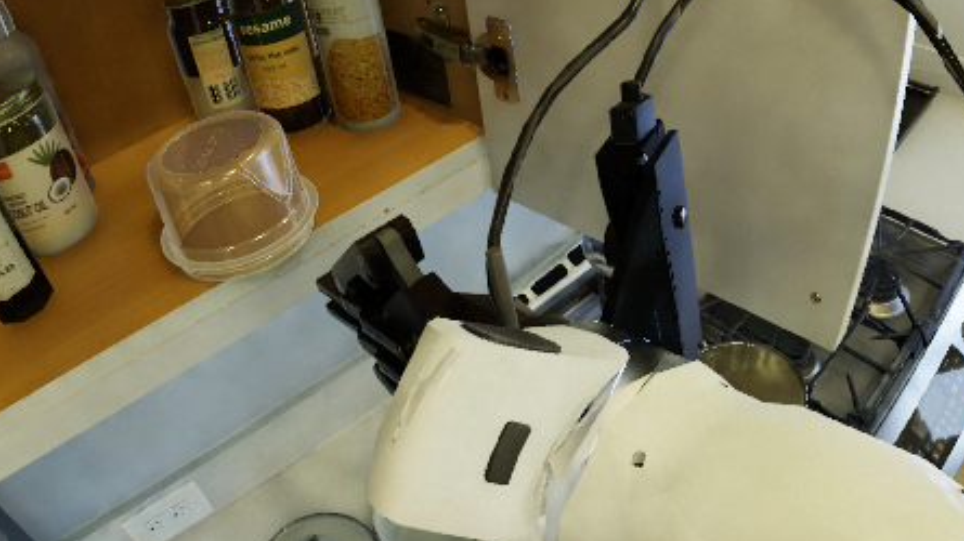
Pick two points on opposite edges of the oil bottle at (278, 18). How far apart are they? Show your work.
Actual size ≈ 6.2 cm
Edges: (234, 30), (307, 11)
Apparent size = √((307 − 234)² + (30 − 11)²) = 75 px
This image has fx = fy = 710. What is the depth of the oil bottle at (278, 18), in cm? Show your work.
Depth = focal length × actual size ÷ apparent size = 710 × 6.2 ÷ 75 = 58.7 cm
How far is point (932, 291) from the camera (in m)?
1.024
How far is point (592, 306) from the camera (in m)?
1.151
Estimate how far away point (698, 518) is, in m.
0.168
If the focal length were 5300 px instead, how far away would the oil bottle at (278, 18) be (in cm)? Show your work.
Depth = focal length × actual size ÷ apparent size = 5300 × 6.2 ÷ 75 = 438.1 cm
